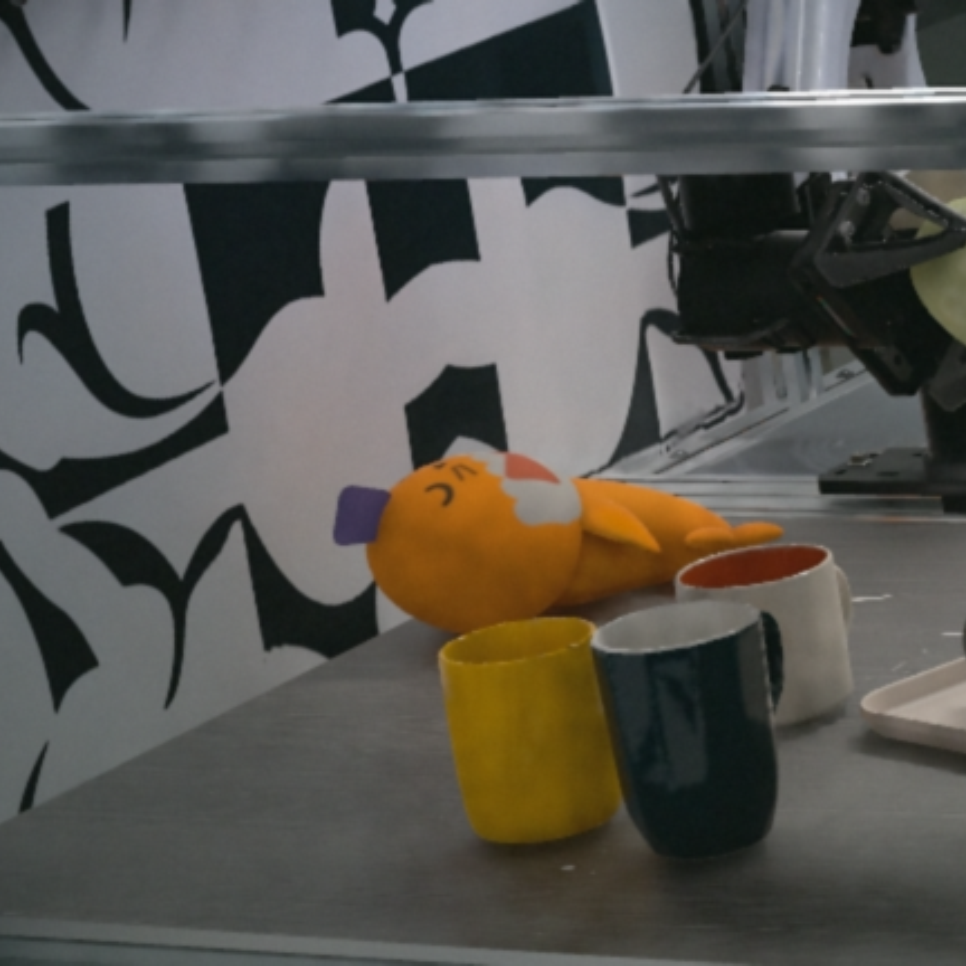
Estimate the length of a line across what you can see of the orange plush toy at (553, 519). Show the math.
True span ≈ 8.7 cm
Edge pixels: (537, 460), (576, 603)
Apparent span = sqrt((576 - 537)^2 + (603 - 460)^2) = 148 px
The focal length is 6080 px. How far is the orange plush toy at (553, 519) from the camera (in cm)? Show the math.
Depth = focal length * true span / apparent span = 6080 * 8.7 / 148 = 357.4 cm
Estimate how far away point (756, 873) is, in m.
2.955
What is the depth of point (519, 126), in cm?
271.0
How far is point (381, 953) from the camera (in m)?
2.951
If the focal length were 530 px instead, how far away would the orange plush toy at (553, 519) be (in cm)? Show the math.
Depth = focal length * true span / apparent span = 530 * 8.7 / 148 = 31.2 cm
